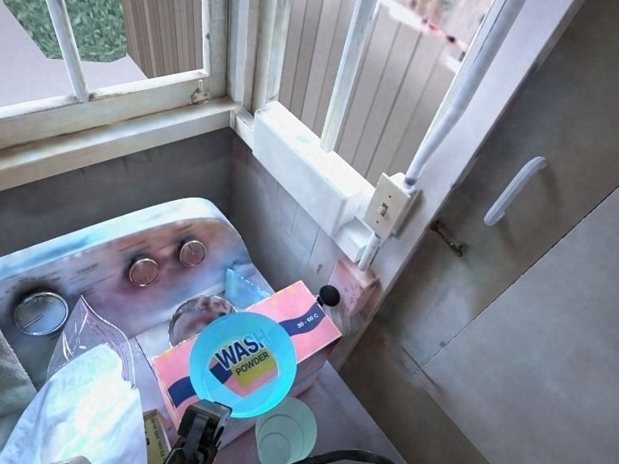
depth excess of the temperature knob at pixel x=146, y=267 over the blue bowl at pixel x=281, y=351: 16 cm.
closer one (the surface at x=2, y=407, the surface at x=428, y=459): The surface at x=2, y=407.
camera depth of the start knob at pixel x=192, y=257: 68 cm.
Euclidean the temperature knob at pixel x=146, y=267–the blue bowl at pixel x=281, y=351: 30 cm.
depth of the surface at x=328, y=133: 70 cm.
